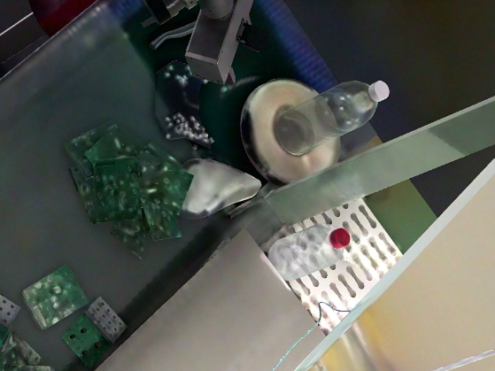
Question: how wide the circuit board at 109,325 is? Roughly is fine. Use a full sentence.
Answer: The circuit board at 109,325 is roughly 6 centimetres across.

Question: Estimate the camera's range to the clear bottle at 308,255. Roughly is fine. Use a full sentence.
Answer: In this image, the depth of the clear bottle at 308,255 is roughly 280 centimetres.

Question: Set the gripper width for the clear bottle at 308,255: how wide is it? Roughly is fine. Use a full sentence.
Answer: From the image, the width of the clear bottle at 308,255 is estimated at 6 centimetres.

